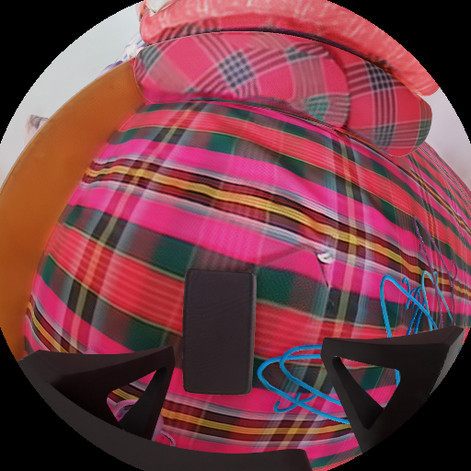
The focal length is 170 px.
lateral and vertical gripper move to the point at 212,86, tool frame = 5.3 cm left and 36.6 cm up.
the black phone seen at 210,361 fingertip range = 9.3 cm.
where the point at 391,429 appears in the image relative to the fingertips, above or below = Below.
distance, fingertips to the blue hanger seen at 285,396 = 13.5 cm.
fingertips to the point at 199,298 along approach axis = 8.5 cm.
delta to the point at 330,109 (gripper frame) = 17.2 cm right, 31.6 cm up and 13.0 cm forward.
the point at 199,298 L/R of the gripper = Left.
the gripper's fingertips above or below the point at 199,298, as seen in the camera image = Below.
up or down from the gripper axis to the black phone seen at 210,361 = Down.
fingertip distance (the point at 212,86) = 39.6 cm.
